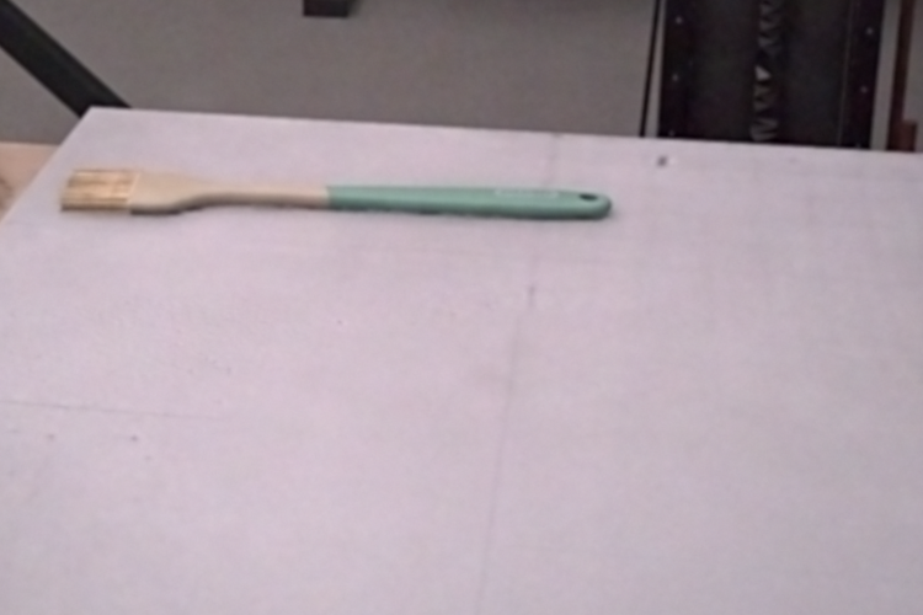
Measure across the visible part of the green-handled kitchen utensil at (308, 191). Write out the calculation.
True size ≈ 19.9 cm
Opposite edges: (61, 190), (598, 194)
Size in pixels = √((598 − 61)² + (194 − 190)²) = 537 px
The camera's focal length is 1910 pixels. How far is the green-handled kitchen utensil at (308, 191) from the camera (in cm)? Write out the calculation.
Depth = focal length × true size ÷ size in pixels = 1910 × 19.9 ÷ 537 = 70.8 cm
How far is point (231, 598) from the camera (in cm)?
48.4
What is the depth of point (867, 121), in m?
1.246
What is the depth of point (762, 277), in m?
0.654
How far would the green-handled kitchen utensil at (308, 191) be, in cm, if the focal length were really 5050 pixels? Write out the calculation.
Depth = focal length × true size ÷ size in pixels = 5050 × 19.9 ÷ 537 = 187.1 cm
